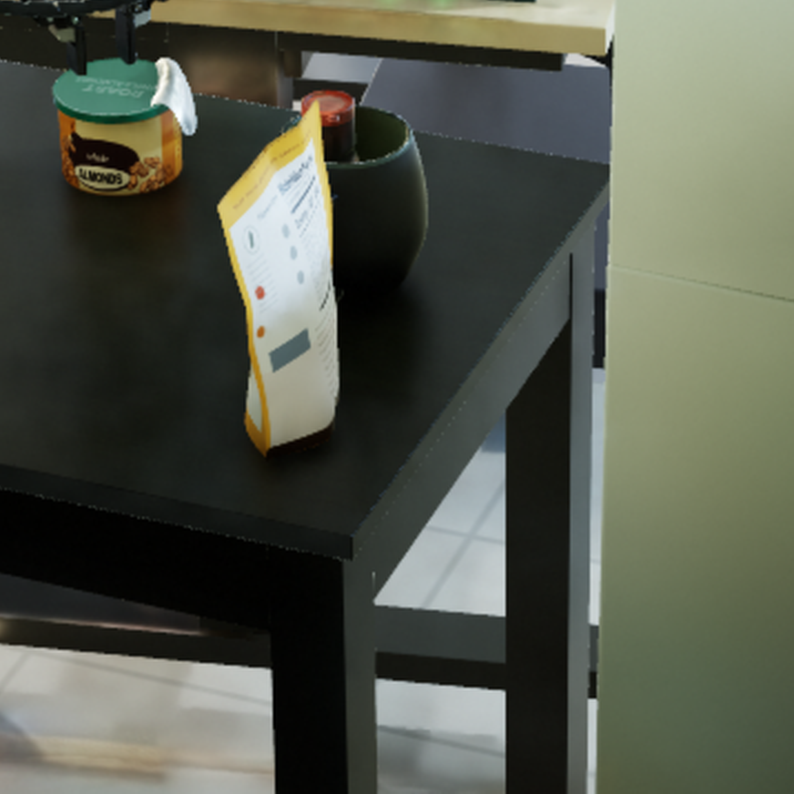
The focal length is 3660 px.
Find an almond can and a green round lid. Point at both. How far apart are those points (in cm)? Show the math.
Almond can: at (100, 160), depth ≈ 254.7 cm
Green round lid: at (125, 85), depth ≈ 256.7 cm
Gap across the image ≈ 5.4 cm
Depth gap = 256.7 − 254.7 = 2.0 cm
Straight-line distance = √(gap across the image² + depth gap²) = √(5.4² + 2.0²) = 5.8 cm
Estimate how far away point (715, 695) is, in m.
2.31
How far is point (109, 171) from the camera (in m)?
2.55
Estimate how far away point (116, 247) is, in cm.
249.5
